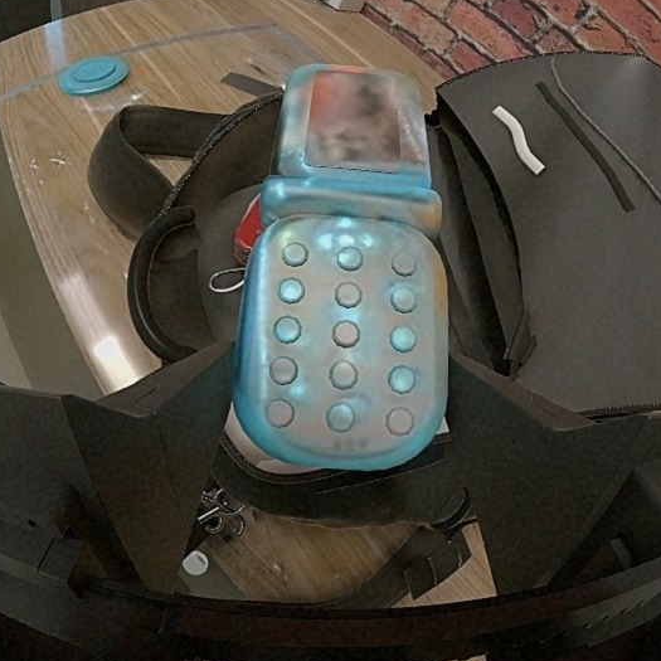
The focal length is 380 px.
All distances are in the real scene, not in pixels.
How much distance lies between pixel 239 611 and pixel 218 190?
1.025 ft

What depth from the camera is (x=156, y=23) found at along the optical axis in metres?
0.431

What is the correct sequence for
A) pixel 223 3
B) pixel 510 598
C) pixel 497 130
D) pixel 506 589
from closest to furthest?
1. pixel 510 598
2. pixel 506 589
3. pixel 497 130
4. pixel 223 3

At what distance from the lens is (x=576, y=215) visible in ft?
0.661

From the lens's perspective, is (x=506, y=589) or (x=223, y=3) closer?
(x=506, y=589)

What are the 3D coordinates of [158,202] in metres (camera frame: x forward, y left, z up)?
(0.280, 0.141, 0.109)

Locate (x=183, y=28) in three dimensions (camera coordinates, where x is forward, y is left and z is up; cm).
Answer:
(44.2, 22.5, 49.2)

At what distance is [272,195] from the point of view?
111mm

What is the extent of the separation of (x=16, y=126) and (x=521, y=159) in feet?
1.729

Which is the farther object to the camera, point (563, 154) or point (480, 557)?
point (480, 557)

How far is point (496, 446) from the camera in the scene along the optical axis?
0.258 ft

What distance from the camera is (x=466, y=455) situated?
3.61 inches

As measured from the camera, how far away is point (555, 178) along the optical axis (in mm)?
212

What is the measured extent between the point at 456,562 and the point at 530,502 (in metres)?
0.257

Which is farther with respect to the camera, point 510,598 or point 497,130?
point 497,130

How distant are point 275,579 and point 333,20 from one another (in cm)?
88.3

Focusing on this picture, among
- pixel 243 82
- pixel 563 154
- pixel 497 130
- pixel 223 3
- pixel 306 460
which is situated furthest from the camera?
pixel 223 3

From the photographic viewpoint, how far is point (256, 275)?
0.107 metres

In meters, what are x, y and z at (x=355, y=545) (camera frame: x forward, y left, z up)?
(0.281, -0.023, -0.179)

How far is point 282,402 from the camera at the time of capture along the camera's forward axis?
0.096m

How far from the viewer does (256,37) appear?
1.577 feet

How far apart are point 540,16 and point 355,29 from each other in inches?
14.10

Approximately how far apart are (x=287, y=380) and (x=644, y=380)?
0.665 feet
